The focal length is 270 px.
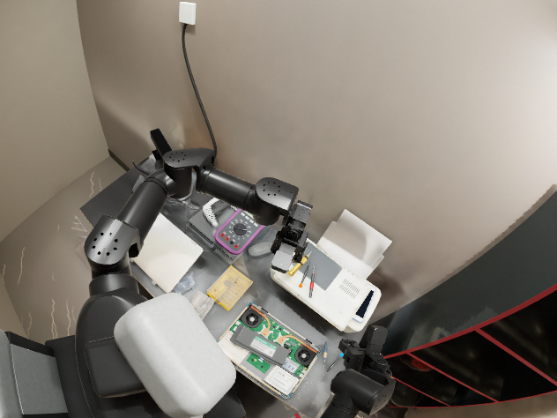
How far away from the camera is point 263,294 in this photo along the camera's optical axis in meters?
1.025

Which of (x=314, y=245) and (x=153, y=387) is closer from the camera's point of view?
(x=153, y=387)

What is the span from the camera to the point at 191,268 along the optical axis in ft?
3.386

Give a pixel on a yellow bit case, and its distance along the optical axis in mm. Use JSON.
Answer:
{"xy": [233, 282], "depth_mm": 1002}

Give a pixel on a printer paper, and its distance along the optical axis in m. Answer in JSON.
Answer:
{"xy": [346, 247], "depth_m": 0.990}

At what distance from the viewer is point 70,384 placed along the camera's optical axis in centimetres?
28.6

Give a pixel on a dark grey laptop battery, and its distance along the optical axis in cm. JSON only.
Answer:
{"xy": [245, 336], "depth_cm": 87.7}

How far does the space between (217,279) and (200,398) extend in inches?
32.09

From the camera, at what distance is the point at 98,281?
15.53 inches

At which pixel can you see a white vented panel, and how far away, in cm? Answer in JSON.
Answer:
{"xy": [338, 288], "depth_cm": 96.0}

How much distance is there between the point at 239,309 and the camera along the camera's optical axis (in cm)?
96.8

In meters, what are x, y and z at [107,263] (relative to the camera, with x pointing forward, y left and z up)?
(0.398, 0.304, -0.096)

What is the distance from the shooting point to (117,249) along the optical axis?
0.424 metres

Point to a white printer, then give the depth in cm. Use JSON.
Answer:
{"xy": [354, 328], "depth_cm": 87.9}

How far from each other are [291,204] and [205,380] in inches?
17.23

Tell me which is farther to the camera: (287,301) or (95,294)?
(287,301)

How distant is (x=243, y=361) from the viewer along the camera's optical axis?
0.841m

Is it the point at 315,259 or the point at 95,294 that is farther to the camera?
the point at 315,259

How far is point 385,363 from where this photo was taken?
0.552 metres

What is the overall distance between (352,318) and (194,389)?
0.785 metres

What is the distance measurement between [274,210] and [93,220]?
966 millimetres

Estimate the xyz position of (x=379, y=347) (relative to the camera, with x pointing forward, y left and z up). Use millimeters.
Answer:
(610, -269, -371)

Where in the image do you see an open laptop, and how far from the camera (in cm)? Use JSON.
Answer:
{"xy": [254, 315], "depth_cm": 95.0}
